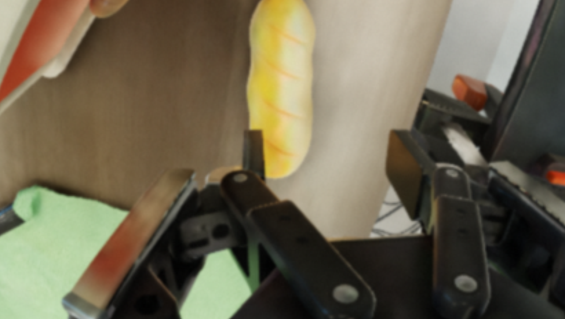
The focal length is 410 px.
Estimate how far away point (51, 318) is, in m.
0.321
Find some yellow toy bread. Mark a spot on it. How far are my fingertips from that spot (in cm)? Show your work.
Where the fingertips would meet: pixel (324, 145), depth ≈ 16.9 cm
Yellow toy bread: pixel (284, 44), depth ≈ 17.0 cm
Forward = object depth - fingertip depth = 17.0 - 16.9 = 0.1 cm
Right of the fingertips ≈ -1.7 cm
Down from the fingertips ≈ -4.5 cm
Total distance = √(forward² + right² + down²) = √(0.1² + (-1.7)² + (-4.5)²) = 4.8 cm
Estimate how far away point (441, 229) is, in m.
0.091
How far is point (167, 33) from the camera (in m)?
0.187
